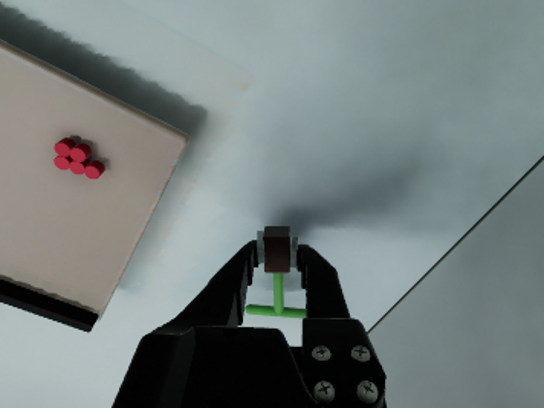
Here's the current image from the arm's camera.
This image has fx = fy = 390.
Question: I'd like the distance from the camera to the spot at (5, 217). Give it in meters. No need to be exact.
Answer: 0.17 meters

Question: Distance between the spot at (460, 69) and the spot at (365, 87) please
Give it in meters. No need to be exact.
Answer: 0.04 meters

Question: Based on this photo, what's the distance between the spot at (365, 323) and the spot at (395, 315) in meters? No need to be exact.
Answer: 0.02 meters

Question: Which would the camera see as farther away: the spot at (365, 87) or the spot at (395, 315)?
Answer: The spot at (395, 315)

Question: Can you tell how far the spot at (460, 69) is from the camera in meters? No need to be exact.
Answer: 0.14 meters

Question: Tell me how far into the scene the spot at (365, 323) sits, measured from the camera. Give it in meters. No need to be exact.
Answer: 0.22 meters

